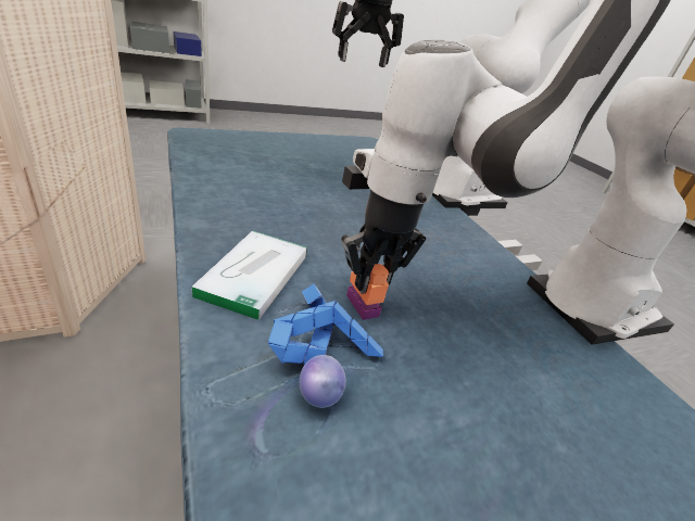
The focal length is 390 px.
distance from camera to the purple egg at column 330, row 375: 46 cm
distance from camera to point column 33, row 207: 113 cm
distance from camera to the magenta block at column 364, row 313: 62 cm
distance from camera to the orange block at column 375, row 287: 60 cm
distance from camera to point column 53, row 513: 97 cm
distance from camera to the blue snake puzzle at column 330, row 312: 55 cm
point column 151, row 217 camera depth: 213 cm
